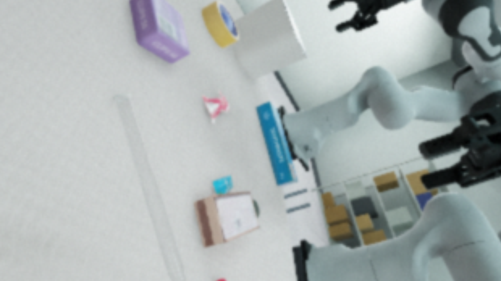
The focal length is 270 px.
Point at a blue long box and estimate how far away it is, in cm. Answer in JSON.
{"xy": [272, 130], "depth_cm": 68.6}
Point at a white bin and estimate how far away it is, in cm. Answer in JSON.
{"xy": [270, 34], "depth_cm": 66.5}
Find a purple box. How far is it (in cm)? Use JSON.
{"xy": [149, 7], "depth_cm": 34.6}
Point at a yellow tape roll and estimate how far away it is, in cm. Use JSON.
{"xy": [217, 8], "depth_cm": 58.3}
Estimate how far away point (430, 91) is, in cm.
87.7
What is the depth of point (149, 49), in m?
0.36
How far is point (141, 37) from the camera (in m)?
0.34
